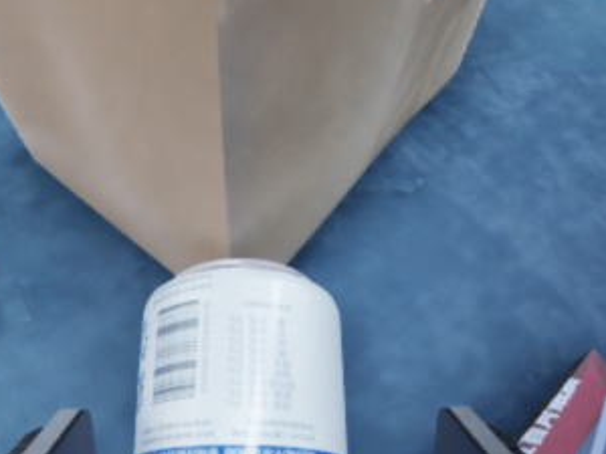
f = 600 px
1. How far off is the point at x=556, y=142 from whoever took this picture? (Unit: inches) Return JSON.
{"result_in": 11.7}
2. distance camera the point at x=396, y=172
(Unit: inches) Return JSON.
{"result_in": 10.8}
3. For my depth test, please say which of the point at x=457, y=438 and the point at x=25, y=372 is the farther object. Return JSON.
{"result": "point at x=25, y=372"}
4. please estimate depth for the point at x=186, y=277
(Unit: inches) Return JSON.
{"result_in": 6.7}
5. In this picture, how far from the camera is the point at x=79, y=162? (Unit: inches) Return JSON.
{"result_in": 8.4}
